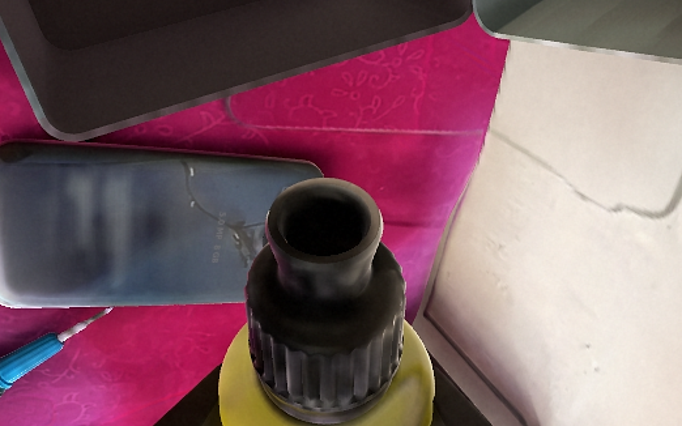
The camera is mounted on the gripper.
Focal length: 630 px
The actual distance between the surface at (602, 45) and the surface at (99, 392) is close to 23.8 cm.
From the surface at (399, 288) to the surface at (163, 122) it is 17.5 cm.
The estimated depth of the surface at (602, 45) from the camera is 14.8 cm.
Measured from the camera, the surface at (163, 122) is 23.0 cm away.
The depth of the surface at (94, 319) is 24.4 cm.
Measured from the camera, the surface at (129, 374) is 27.3 cm away.
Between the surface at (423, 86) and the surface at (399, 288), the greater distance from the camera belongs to the surface at (423, 86).
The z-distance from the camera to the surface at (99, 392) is 27.1 cm.
